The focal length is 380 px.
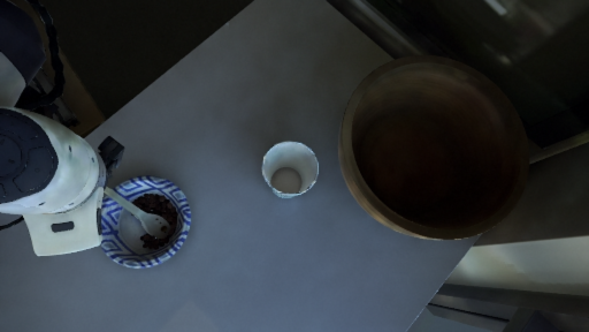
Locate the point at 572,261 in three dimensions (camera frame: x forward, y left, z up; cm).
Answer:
(52.5, -38.8, -13.2)

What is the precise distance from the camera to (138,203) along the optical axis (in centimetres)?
66.0

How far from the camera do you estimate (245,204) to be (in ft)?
2.242

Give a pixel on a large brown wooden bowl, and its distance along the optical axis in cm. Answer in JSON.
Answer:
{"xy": [433, 172], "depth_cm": 70.7}

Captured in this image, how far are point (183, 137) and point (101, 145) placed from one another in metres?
0.193

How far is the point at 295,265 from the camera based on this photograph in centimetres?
66.3

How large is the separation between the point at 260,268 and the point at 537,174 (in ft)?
1.821

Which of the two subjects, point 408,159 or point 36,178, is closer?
point 36,178

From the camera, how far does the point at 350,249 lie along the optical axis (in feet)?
2.230

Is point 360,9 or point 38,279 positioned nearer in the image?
point 38,279

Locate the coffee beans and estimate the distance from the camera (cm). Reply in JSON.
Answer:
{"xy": [157, 201], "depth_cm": 66.0}

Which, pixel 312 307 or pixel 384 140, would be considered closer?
pixel 312 307

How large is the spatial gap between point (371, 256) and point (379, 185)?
13.0 centimetres

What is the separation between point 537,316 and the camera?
2.035 feet

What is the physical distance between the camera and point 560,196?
590 mm

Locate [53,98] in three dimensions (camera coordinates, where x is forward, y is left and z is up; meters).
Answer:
(0.429, 0.275, 0.077)

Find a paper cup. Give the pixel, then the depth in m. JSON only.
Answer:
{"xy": [296, 168], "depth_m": 0.697}

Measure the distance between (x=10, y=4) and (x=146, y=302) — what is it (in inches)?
18.67

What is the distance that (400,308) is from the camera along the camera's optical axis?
66.1cm

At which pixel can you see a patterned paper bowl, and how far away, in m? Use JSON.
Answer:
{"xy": [125, 251], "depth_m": 0.624}

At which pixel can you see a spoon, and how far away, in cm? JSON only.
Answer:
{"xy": [152, 228], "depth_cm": 64.9}

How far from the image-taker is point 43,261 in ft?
2.060
